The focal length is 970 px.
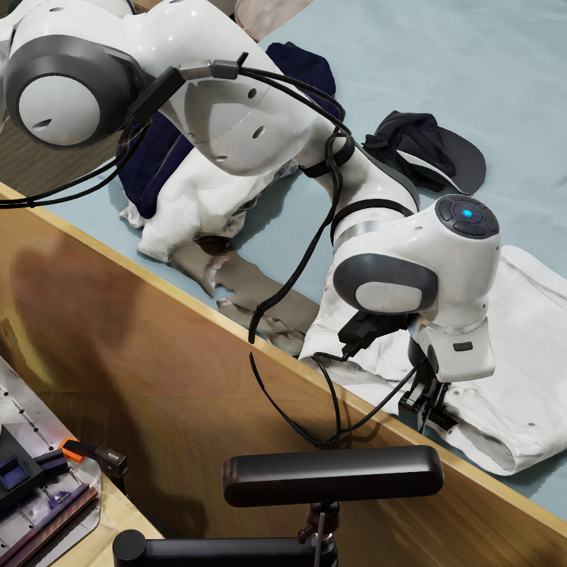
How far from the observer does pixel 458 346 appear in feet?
3.510

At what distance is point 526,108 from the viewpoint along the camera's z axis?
1.860 metres

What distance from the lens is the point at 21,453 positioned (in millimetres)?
1246

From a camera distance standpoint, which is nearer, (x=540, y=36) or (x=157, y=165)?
(x=157, y=165)

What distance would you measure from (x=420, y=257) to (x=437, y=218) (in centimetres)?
4.4

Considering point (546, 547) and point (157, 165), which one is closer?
point (546, 547)

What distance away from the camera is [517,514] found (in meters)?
1.054

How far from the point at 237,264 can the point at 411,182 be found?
457 mm

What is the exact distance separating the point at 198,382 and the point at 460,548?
40.5 centimetres

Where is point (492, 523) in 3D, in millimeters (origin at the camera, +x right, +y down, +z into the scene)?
(235, 271, 1091)

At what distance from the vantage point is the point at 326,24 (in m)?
2.000

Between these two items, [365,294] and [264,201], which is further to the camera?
[264,201]

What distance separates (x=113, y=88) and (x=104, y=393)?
0.795m

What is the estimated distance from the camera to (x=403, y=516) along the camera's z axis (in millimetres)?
1188

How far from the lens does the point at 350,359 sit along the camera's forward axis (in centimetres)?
132.7

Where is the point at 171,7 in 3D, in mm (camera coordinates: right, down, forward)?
(-99, -244, 853)

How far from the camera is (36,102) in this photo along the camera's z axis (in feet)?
2.621
